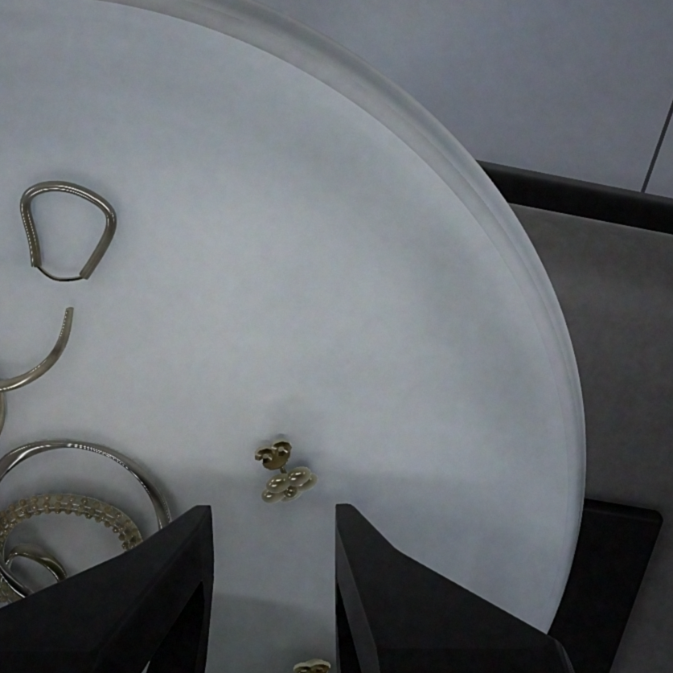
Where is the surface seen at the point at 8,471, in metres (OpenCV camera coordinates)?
(-0.067, 0.028, 0.203)

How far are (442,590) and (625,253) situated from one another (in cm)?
41.1

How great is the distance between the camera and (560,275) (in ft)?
1.61

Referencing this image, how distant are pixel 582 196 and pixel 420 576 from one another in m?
0.48

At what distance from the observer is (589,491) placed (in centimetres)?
52.9

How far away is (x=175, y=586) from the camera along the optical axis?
137 mm

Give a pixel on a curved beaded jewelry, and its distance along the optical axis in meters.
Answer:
[104, 515], 0.205 meters

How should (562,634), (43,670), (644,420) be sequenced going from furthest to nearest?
(562,634)
(644,420)
(43,670)

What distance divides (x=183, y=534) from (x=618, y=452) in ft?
1.35

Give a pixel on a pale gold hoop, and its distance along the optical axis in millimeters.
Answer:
(6, 386), 194 millimeters

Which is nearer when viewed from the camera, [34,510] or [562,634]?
[34,510]

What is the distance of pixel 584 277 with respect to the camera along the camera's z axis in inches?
19.39

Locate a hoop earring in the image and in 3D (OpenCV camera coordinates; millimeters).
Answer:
[32,245], at (-57, -17, 185)

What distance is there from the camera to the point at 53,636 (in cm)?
10.3

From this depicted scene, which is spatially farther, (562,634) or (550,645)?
(562,634)

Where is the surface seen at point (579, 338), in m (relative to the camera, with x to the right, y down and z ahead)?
(0.122, 0.001, 0.498)

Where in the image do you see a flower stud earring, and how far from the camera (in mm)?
(270, 454), 198 mm

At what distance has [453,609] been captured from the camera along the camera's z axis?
0.366ft

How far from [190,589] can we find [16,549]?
7.5cm

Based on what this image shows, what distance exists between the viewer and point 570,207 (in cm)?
56.7

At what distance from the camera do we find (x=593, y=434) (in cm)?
51.8
